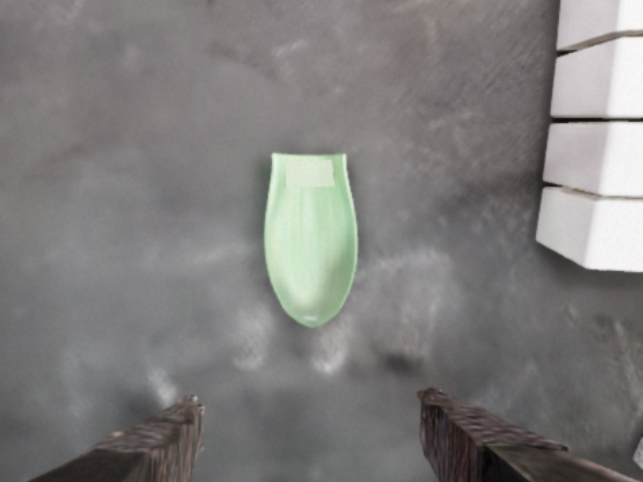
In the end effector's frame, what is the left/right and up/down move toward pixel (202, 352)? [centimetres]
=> Left by 4.1 cm, then down by 3.7 cm.
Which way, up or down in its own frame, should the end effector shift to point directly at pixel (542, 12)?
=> Up.
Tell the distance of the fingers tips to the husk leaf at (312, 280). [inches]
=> 3.0 in.
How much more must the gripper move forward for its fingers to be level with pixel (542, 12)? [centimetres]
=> 9.2 cm.
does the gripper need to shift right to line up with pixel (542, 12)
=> Yes.
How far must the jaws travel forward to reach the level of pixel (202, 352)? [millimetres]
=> 77 mm.
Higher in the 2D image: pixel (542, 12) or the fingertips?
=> Pixel (542, 12).
